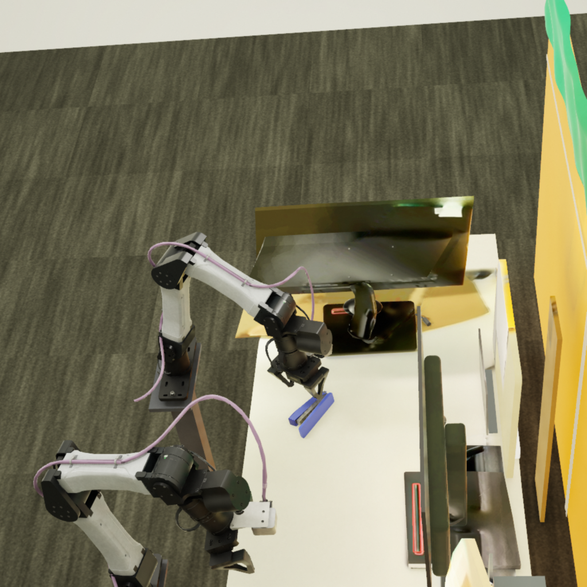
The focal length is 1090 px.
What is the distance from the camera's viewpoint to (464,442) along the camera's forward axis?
6.827 ft

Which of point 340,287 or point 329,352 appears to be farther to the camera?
point 340,287

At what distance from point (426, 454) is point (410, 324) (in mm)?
625

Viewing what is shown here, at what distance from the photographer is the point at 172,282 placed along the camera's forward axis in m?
2.343

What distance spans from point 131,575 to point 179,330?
615 mm

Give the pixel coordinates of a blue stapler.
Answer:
[302,416]

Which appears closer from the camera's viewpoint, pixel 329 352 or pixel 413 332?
pixel 329 352

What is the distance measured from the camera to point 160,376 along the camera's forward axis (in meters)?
2.495

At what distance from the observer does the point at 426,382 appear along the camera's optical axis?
7.214ft

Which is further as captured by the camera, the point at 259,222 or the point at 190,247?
the point at 259,222

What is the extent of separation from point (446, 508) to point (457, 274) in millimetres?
766

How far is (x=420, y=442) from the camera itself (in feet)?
6.448

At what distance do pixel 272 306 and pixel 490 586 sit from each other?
85.5 cm

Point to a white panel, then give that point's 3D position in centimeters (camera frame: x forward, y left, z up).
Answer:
[502, 306], at (238.2, -45.7, -2.8)

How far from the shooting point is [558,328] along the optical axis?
102.81 inches

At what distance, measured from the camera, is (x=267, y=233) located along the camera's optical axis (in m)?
2.522

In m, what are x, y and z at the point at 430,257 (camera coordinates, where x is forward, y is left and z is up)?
(2.524, -0.318, 0.084)

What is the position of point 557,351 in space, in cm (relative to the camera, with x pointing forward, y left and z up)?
(261.4, -63.3, -13.8)

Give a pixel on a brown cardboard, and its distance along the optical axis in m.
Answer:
[551, 373], 2.735 m

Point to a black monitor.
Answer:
(433, 237)

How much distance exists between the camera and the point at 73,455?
1905mm

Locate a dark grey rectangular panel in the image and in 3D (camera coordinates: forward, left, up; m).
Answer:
(492, 429), at (2.462, -0.449, -0.306)
